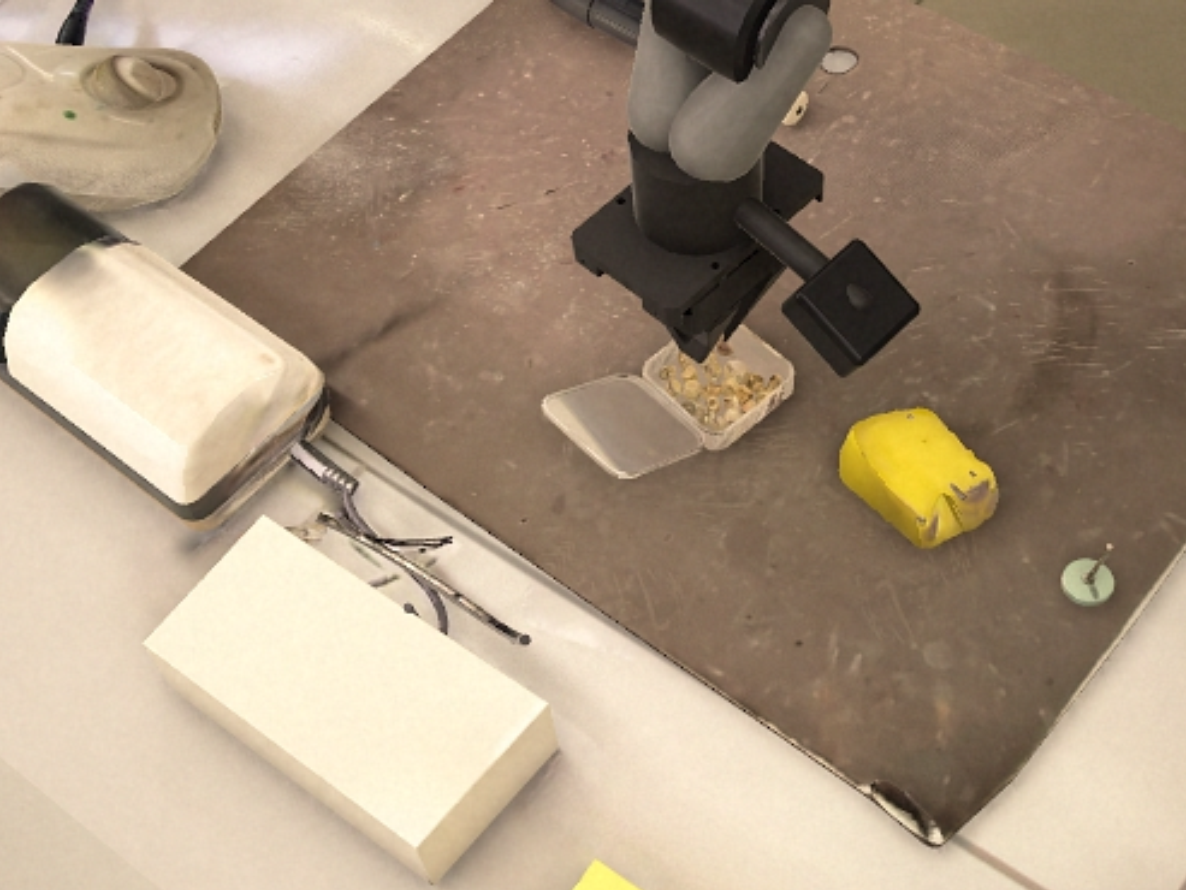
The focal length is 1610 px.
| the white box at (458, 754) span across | 8.8 cm |
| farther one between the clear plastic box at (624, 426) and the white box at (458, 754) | The clear plastic box |
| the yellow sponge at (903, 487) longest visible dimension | 7.1 cm |
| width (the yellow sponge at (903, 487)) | 5.0 cm |
